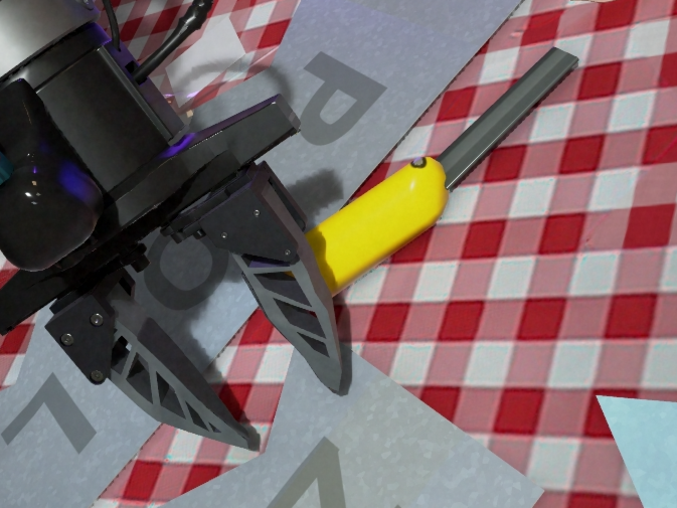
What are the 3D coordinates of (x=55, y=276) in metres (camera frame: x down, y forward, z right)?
(0.009, 0.442, -0.111)

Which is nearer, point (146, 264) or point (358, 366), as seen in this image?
point (146, 264)

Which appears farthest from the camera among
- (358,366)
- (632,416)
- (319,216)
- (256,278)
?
(319,216)

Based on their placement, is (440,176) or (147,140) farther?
(440,176)

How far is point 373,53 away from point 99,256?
0.222 m

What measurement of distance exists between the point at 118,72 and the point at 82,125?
26 millimetres

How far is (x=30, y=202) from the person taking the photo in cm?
36.0

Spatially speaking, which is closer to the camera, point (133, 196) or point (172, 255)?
point (133, 196)

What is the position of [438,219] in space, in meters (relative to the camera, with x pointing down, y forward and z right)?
(-0.015, 0.508, 0.045)

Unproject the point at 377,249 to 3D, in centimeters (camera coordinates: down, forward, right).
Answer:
(-0.2, 50.8, 1.8)

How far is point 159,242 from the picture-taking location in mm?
609

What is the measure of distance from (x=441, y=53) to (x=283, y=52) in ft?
0.359

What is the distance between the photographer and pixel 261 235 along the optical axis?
42.1cm

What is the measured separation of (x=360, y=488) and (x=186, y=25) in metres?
0.192

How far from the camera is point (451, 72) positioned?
0.555 meters

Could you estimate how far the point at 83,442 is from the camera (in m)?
0.562

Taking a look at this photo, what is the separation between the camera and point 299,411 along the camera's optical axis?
0.491m

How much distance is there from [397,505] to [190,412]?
9.3 centimetres

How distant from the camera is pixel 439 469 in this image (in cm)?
43.4

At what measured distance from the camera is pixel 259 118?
1.367 ft

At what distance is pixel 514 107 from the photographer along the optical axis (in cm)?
51.2

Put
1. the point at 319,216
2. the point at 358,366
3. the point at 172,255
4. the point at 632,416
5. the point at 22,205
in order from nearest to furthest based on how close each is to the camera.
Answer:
the point at 22,205
the point at 632,416
the point at 358,366
the point at 319,216
the point at 172,255

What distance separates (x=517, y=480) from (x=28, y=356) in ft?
1.057
